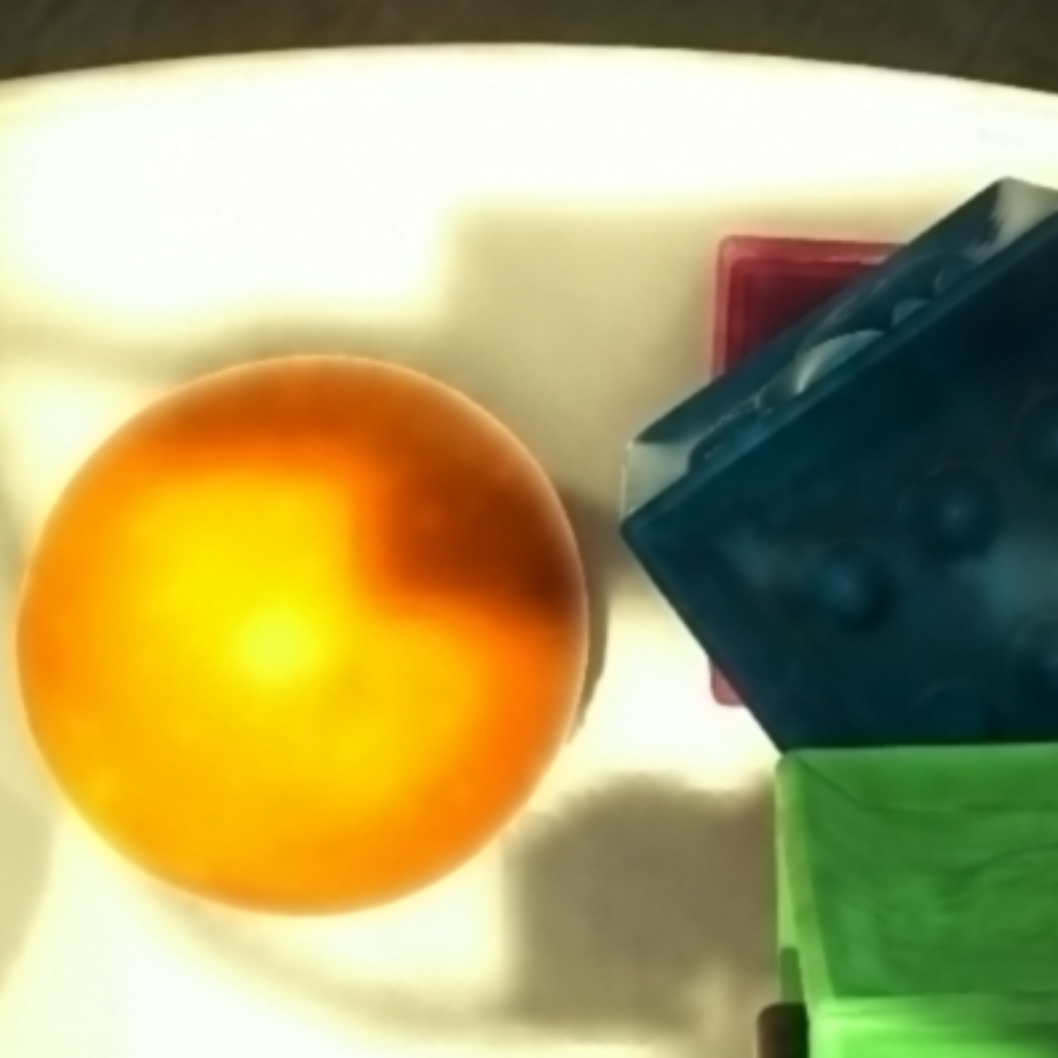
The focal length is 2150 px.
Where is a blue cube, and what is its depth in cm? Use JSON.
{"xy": [899, 479], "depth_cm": 20.3}
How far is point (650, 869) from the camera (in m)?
0.32
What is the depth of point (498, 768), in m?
0.26
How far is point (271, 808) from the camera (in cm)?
24.5
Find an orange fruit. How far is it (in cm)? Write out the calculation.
Position in the image: (313, 557)
Edge pixels: (16, 637), (587, 637)
Size in pixels = 587 - 16 = 571 px
Actual size: about 6.7 cm
Depth = focal length * actual size / size in pixels = 2150 * 6.7 / 571 = 25.2 cm
